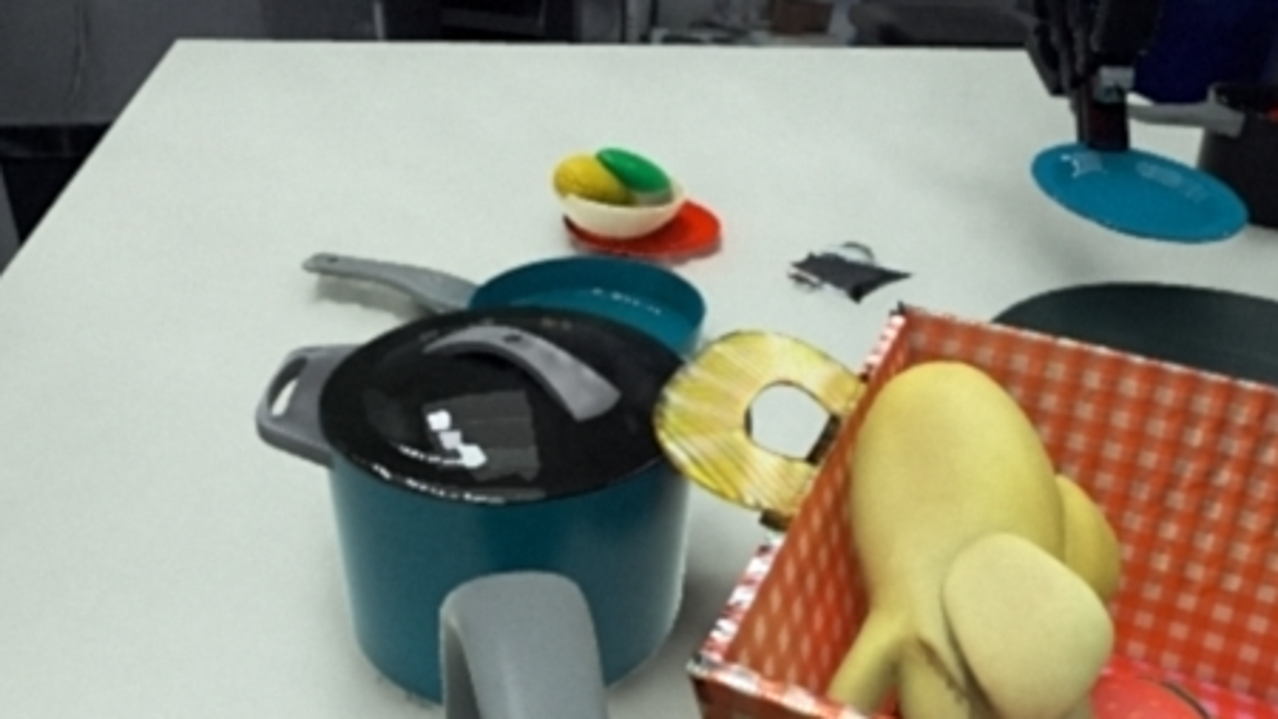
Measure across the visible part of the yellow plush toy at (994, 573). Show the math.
True size ≈ 6.6 cm
Edge pixels: (855, 558), (1118, 587)
Size in pixels = √((1118 − 855)² + (587 − 558)²) = 265 px
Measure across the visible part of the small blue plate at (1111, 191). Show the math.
True size ≈ 9.7 cm
Edge pixels: (1034, 158), (1243, 228)
Size in pixels = √((1243 − 1034)² + (228 − 158)²) = 220 px
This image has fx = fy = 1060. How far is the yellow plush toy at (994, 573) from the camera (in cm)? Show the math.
Depth = focal length × true size ÷ size in pixels = 1060 × 6.6 ÷ 265 = 26.4 cm
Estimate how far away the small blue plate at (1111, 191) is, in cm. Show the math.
Depth = focal length × true size ÷ size in pixels = 1060 × 9.7 ÷ 220 = 46.7 cm
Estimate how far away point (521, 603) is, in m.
0.183
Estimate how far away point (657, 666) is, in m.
0.336
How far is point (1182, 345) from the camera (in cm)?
54.7
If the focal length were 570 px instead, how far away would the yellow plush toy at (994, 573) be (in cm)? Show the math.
Depth = focal length × true size ÷ size in pixels = 570 × 6.6 ÷ 265 = 14.2 cm
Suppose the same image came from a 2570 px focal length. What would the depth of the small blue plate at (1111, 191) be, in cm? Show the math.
Depth = focal length × true size ÷ size in pixels = 2570 × 9.7 ÷ 220 = 113.3 cm
